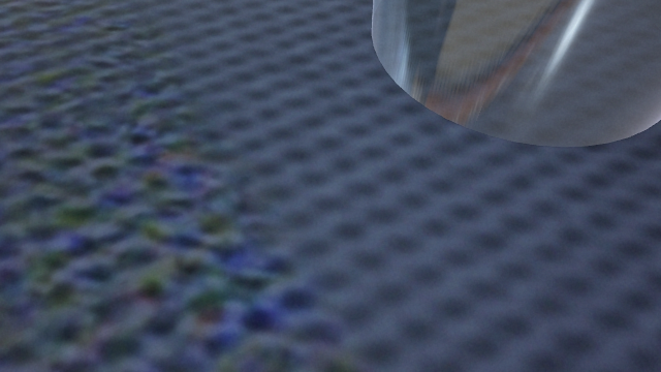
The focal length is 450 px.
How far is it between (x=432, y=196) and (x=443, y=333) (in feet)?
0.090

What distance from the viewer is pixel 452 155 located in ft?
0.316

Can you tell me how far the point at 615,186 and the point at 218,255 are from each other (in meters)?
0.080

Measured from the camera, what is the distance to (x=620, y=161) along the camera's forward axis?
3.76 inches

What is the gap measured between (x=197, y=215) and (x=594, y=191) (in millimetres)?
79

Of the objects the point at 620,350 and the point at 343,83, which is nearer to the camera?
the point at 620,350

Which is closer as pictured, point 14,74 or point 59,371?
point 59,371

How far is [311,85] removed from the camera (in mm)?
109

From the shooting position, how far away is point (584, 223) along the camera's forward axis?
86mm

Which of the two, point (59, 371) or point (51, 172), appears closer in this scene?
point (59, 371)

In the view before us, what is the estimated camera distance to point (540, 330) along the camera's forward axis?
7.4 centimetres

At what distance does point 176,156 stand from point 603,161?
0.091 metres

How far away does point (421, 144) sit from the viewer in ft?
0.322

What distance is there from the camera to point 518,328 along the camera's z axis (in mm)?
74

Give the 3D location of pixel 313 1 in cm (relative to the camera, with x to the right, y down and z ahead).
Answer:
(-0.5, -5.4, 13.1)

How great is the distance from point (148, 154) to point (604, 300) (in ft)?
0.301

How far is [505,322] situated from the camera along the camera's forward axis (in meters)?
0.075

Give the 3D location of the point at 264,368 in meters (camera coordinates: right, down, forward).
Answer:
(-0.010, 0.028, 0.070)

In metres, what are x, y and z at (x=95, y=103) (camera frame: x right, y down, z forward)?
(-0.055, -0.019, 0.105)

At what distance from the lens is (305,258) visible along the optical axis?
0.081 meters

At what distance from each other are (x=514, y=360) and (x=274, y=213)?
0.048 metres
